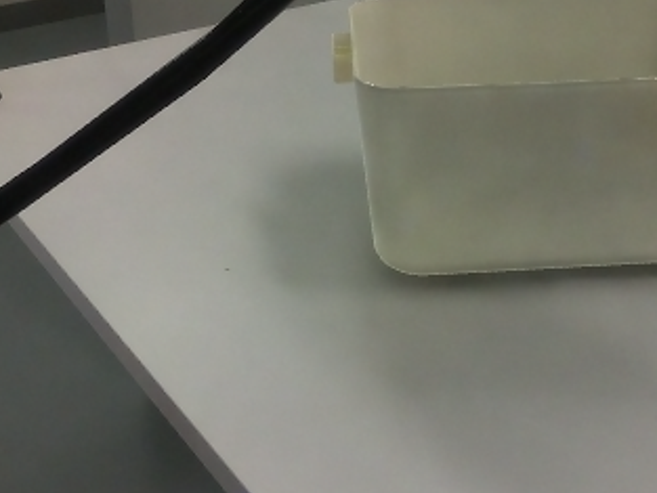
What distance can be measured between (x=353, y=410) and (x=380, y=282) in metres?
0.14

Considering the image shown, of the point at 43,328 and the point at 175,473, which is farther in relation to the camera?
the point at 43,328

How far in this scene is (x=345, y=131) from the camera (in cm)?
101.6

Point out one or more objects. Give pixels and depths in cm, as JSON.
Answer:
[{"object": "white box", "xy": [626, 137], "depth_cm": 72.8}]

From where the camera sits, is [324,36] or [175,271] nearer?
[175,271]

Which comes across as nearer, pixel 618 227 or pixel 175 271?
pixel 618 227

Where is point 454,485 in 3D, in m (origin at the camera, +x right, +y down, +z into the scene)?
(0.061, 0.116, 0.610)

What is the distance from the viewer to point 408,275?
0.80m

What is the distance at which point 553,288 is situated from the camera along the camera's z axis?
2.534ft

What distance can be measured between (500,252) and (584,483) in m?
0.20

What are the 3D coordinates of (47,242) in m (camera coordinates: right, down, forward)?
(-0.193, -0.003, 0.868)

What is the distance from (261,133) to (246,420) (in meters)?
0.40

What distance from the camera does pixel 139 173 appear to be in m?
0.96

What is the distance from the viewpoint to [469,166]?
2.417 feet

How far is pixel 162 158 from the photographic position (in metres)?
0.99

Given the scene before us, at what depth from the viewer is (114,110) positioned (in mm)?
196

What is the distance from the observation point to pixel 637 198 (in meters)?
0.75

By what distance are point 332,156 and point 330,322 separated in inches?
9.76
